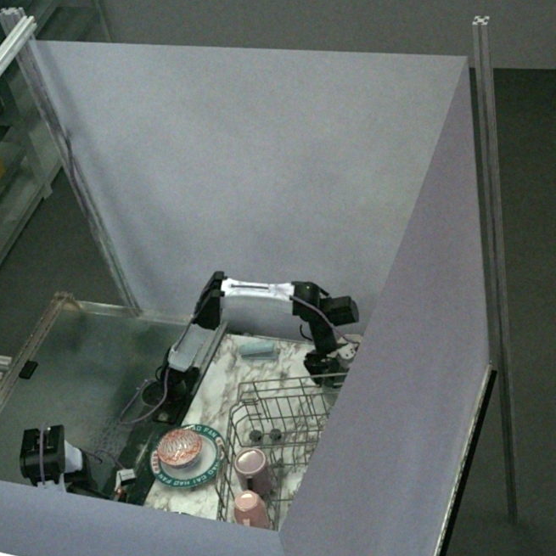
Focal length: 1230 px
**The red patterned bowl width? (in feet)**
0.4 ft

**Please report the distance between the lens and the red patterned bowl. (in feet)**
10.5 ft

